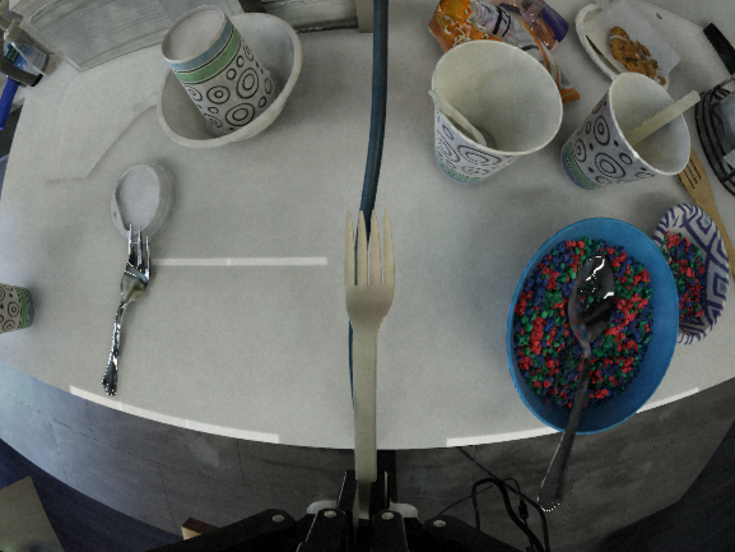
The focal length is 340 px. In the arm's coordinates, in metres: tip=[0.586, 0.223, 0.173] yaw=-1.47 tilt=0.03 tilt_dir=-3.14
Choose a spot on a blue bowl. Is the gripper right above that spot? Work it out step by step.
Blue bowl: at (651, 256)
Spot straight below the gripper: (378, 395)
Error right in the picture ~ 0.240 m
Error up in the picture ~ 0.119 m
Picture right, in the arm's axes = (cos(yaw), sin(yaw)) = (cos(-1.47), sin(-1.47)) = (0.101, -0.995)
Picture up, in the arm's axes = (-sin(yaw), cos(yaw)) = (0.995, 0.101)
Move = error right * picture right + error up * picture up = 0.240 * (0.101, -0.995) + 0.119 * (0.995, 0.101) = (0.143, -0.227) m
New position = tip + move = (0.586, 0.223) + (0.143, -0.227) = (0.729, -0.004) m
Distance to move = sqrt(0.143**2 + (-0.227)**2) = 0.268 m
Lined up (within 0.02 m)? 0.268 >= 0.02, so no
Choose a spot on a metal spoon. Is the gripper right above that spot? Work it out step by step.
Metal spoon: at (594, 324)
Spot straight below the gripper: (378, 395)
Error right in the picture ~ 0.190 m
Error up in the picture ~ 0.062 m
Picture right, in the arm's axes = (cos(yaw), sin(yaw)) = (cos(-1.47), sin(-1.47)) = (0.101, -0.995)
Picture up, in the arm's axes = (-sin(yaw), cos(yaw)) = (0.995, 0.101)
Move = error right * picture right + error up * picture up = 0.190 * (0.101, -0.995) + 0.062 * (0.995, 0.101) = (0.081, -0.183) m
New position = tip + move = (0.586, 0.223) + (0.081, -0.183) = (0.667, 0.040) m
Distance to move = sqrt(0.081**2 + (-0.183)**2) = 0.200 m
Lined up (within 0.02 m)? 0.200 >= 0.02, so no
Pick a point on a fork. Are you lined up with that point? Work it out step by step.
Fork: at (135, 279)
Spot straight below the gripper: (378, 395)
Error right in the picture ~ -0.261 m
Error up in the picture ~ 0.099 m
Picture right, in the arm's axes = (cos(yaw), sin(yaw)) = (cos(-1.47), sin(-1.47)) = (0.101, -0.995)
Picture up, in the arm's axes = (-sin(yaw), cos(yaw)) = (0.995, 0.101)
Move = error right * picture right + error up * picture up = -0.261 * (0.101, -0.995) + 0.099 * (0.995, 0.101) = (0.072, 0.270) m
New position = tip + move = (0.586, 0.223) + (0.072, 0.270) = (0.658, 0.493) m
Distance to move = sqrt(0.072**2 + 0.270**2) = 0.279 m
Lined up (within 0.02 m)? 0.279 >= 0.02, so no
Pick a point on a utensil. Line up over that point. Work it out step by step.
Utensil: at (665, 119)
Spot straight below the gripper: (378, 395)
Error right in the picture ~ 0.239 m
Error up in the picture ~ 0.230 m
Picture right, in the arm's axes = (cos(yaw), sin(yaw)) = (cos(-1.47), sin(-1.47)) = (0.101, -0.995)
Picture up, in the arm's axes = (-sin(yaw), cos(yaw)) = (0.995, 0.101)
Move = error right * picture right + error up * picture up = 0.239 * (0.101, -0.995) + 0.230 * (0.995, 0.101) = (0.253, -0.215) m
New position = tip + move = (0.586, 0.223) + (0.253, -0.215) = (0.839, 0.008) m
Distance to move = sqrt(0.253**2 + (-0.215)**2) = 0.332 m
Lined up already (within 0.02 m)? 0.332 >= 0.02, so no
